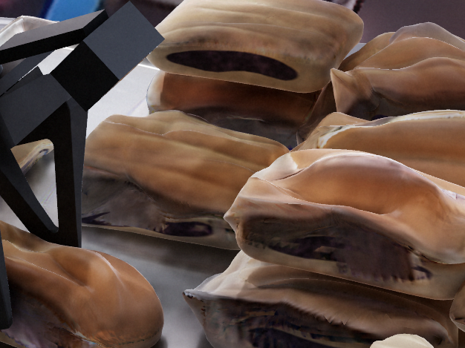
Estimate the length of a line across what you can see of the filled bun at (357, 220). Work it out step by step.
True span ≈ 5.6 cm
Edge pixels: (345, 278), (373, 154)
Apparent span = √((373 − 345)² + (278 − 154)²) = 127 px
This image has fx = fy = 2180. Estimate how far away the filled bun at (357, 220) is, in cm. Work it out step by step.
Depth = focal length × true span / apparent span = 2180 × 5.6 / 127 = 96.1 cm
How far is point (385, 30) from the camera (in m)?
2.542
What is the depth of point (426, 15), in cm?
252.1
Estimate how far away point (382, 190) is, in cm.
92.8
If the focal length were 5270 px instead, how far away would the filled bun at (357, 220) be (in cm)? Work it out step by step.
Depth = focal length × true span / apparent span = 5270 × 5.6 / 127 = 232.4 cm
